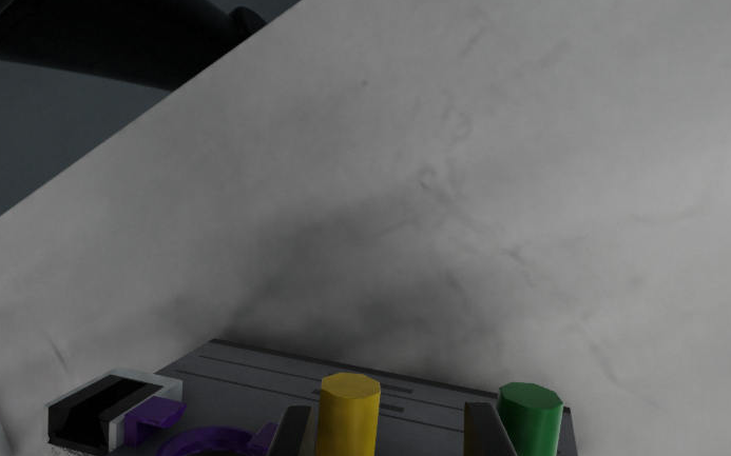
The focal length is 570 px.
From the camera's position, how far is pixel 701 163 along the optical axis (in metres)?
0.20

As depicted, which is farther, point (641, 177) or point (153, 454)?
point (641, 177)

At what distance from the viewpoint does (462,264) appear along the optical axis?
9.22 inches

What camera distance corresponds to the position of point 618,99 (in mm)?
210

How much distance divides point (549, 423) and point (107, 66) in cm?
44.8

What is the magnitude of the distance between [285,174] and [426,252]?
71 millimetres

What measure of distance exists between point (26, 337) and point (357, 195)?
19.6 cm

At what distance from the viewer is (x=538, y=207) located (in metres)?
0.22

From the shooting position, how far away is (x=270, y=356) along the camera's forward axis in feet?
0.83

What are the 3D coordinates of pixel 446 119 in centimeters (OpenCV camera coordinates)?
(3.3, -4.4, 22.9)

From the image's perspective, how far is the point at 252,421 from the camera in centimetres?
19.5

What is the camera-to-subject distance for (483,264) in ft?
0.76

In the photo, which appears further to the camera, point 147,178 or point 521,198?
point 147,178

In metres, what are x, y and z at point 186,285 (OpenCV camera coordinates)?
(-0.085, 0.027, 0.272)

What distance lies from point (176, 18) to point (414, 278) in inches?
14.53

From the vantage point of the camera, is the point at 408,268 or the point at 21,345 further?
the point at 21,345

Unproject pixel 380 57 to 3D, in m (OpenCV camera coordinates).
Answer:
(0.006, -0.070, 0.233)

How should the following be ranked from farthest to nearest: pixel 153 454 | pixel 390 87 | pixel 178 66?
pixel 178 66 > pixel 390 87 > pixel 153 454

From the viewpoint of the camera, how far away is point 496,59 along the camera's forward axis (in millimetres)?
220

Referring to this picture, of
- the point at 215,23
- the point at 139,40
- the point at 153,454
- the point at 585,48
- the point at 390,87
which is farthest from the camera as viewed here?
the point at 215,23

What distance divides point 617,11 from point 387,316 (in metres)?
0.15

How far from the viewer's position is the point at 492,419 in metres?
0.12

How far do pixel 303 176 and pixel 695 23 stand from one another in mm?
162
